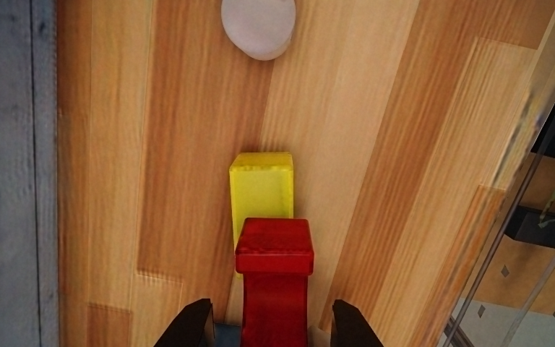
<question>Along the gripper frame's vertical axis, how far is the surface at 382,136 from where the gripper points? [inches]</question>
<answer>up by 2.9 in</answer>
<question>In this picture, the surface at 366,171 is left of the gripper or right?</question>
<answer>right</answer>
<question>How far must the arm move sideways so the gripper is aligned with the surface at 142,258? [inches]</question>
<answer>left by 3.1 in</answer>
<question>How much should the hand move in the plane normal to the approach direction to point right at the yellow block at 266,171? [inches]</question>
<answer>left by 0.1 in and up by 2.5 in</answer>
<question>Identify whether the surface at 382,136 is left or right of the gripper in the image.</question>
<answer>right</answer>
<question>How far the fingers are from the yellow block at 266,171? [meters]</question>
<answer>roughly 0.065 m</answer>
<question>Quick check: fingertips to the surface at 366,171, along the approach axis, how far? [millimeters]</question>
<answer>roughly 45 mm</answer>
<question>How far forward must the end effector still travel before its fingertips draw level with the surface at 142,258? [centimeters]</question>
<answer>roughly 4.9 cm</answer>
